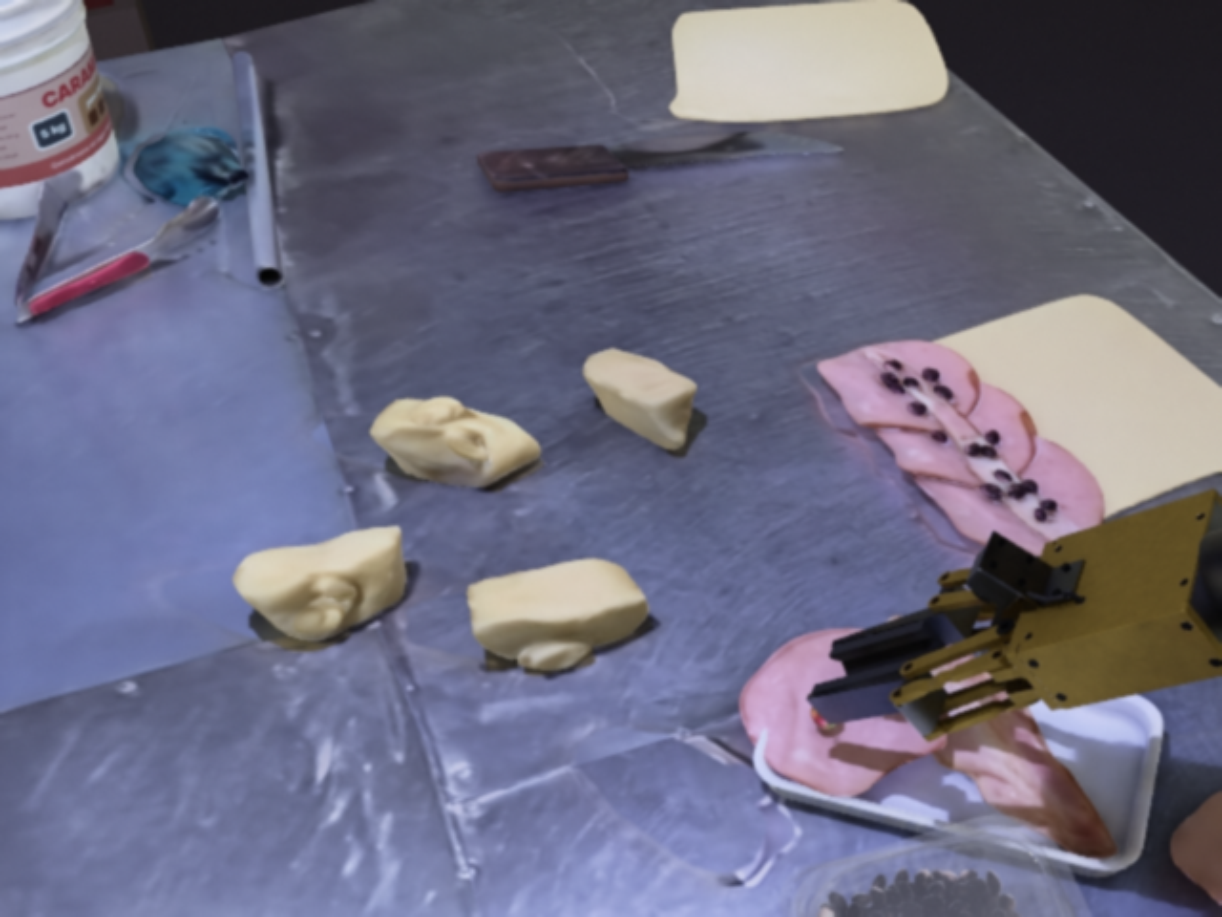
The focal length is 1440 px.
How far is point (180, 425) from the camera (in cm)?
114.3
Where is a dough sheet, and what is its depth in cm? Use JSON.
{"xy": [1096, 407], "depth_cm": 106.1}
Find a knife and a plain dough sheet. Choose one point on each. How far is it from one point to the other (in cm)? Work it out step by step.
Knife: pixel (686, 149), depth ≈ 139.5 cm
Plain dough sheet: pixel (900, 54), depth ≈ 151.8 cm
Gap in the image plane ≈ 26.5 cm
Depth gap = 151.8 - 139.5 = 12.3 cm
Distance = √(gap in the image plane² + depth gap²) = √(26.5² + 12.3²) = 29.2 cm
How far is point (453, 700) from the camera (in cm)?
90.6
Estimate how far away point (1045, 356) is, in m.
1.111
